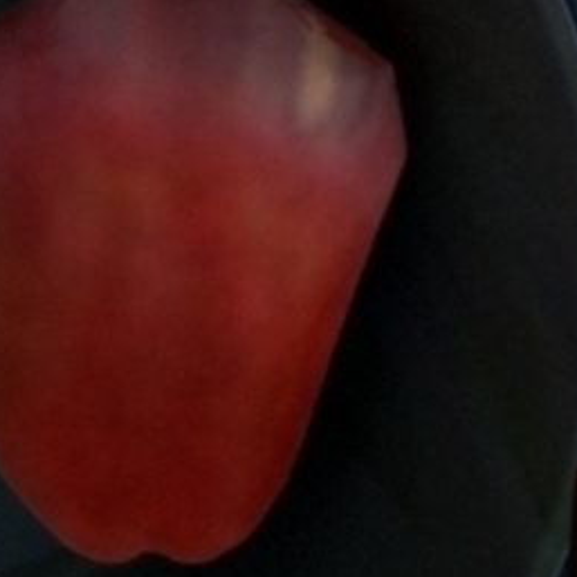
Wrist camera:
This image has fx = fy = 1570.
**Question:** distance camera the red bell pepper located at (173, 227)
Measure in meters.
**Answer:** 0.190 meters, roughly.

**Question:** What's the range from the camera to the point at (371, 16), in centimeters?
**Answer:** About 22.7 centimeters.

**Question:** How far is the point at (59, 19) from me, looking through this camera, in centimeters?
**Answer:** About 18.8 centimeters from the camera.

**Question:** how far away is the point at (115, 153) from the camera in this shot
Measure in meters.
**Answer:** Somewhere near 0.186 meters.

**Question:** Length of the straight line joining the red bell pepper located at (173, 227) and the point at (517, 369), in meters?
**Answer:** Looks like 0.050 meters.

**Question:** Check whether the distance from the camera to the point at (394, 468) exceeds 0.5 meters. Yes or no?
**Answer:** No.

